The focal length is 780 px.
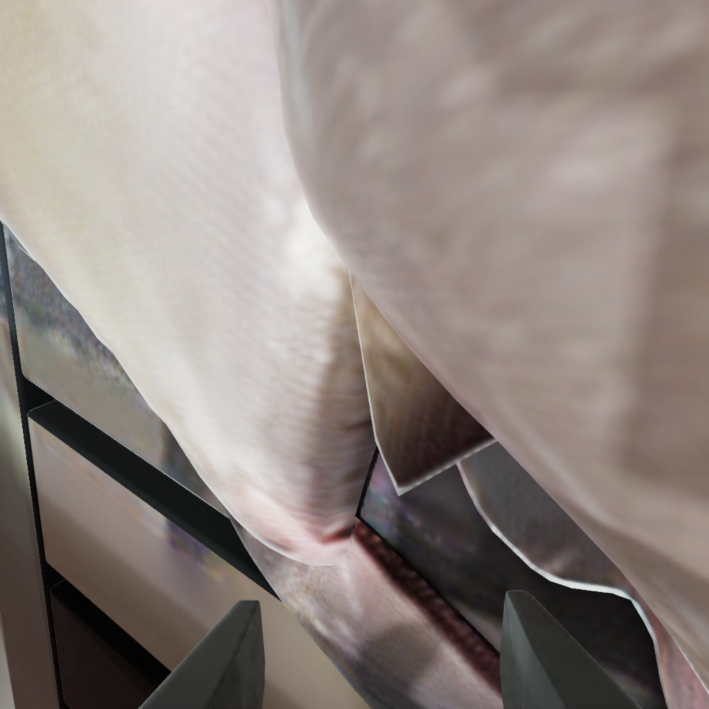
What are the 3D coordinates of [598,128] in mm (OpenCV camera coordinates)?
(20, -18, 63)

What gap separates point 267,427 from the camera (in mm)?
159

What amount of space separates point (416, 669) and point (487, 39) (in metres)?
0.158

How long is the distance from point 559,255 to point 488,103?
1.4 cm

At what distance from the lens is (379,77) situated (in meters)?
0.071

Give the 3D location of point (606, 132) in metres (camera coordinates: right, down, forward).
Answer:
(0.020, -0.018, 0.063)

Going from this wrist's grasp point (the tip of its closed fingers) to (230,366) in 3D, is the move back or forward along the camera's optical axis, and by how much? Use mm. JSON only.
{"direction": "forward", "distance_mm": 46}

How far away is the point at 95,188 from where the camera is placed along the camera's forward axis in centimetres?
15.2

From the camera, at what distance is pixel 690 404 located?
0.216ft

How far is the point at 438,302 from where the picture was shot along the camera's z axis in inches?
3.07

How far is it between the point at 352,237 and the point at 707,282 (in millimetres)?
37

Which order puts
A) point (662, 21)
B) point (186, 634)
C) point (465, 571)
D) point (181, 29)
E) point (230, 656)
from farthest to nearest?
point (186, 634) → point (465, 571) → point (181, 29) → point (230, 656) → point (662, 21)

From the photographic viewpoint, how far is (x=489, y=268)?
7.1cm

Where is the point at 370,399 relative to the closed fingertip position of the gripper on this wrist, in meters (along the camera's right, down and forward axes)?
(-0.001, -0.031, 0.025)

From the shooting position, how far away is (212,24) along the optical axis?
0.124 meters

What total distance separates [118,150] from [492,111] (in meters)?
0.095

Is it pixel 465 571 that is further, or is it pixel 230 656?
pixel 465 571

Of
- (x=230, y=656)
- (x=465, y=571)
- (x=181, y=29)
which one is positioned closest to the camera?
(x=230, y=656)

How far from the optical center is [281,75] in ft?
0.280

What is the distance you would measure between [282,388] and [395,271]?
74mm

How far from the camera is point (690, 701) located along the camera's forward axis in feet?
0.419

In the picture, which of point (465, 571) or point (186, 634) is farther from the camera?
point (186, 634)

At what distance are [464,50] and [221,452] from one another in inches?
4.86

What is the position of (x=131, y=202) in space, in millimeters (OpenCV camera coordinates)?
(-42, -29, 147)

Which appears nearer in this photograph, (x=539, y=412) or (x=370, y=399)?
(x=539, y=412)

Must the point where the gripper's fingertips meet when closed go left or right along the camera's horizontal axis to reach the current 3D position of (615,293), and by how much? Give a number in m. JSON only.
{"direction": "right", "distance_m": 0.018}

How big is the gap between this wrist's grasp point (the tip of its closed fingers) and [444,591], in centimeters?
7.2
